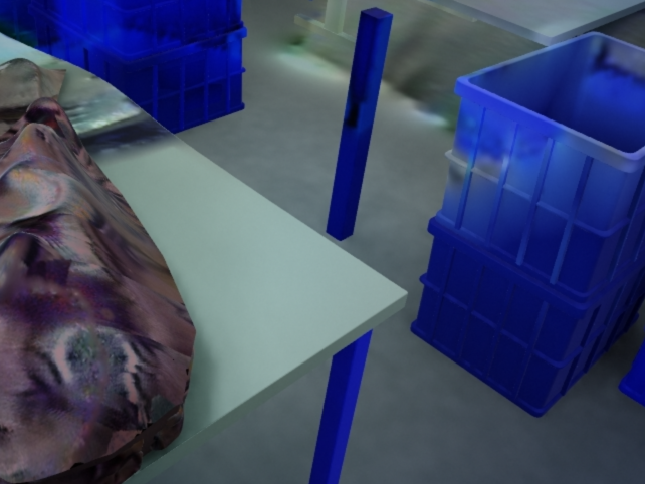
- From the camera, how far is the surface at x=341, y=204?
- 7.4 ft
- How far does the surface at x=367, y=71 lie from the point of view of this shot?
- 6.5 ft
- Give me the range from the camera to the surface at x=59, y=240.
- 2.4 ft
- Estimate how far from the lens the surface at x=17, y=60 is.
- 4.2 ft
